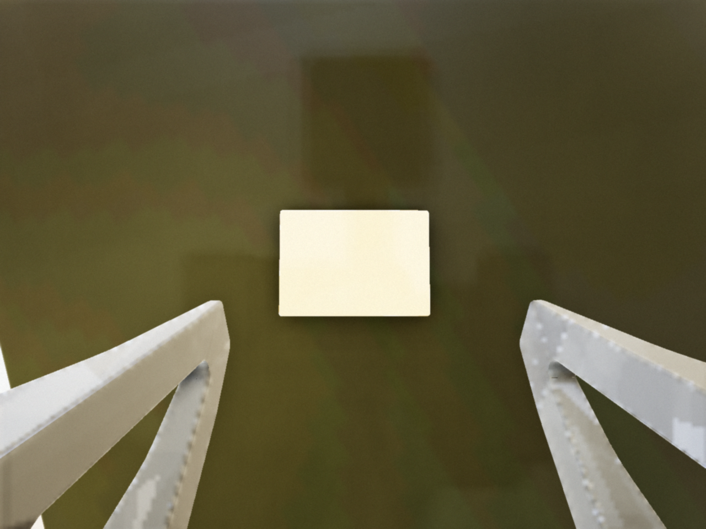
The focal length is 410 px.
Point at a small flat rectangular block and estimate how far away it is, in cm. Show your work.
Position in the image: (364, 277)
Edges: (279, 263), (429, 263)
Apparent size = 429 - 279 = 150 px
Real size ≈ 4.8 cm
Depth = focal length · real size / apparent size = 410 · 4.8 / 150 = 13.1 cm
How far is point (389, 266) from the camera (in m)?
0.131
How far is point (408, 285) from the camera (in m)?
0.130
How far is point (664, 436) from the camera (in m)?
0.058
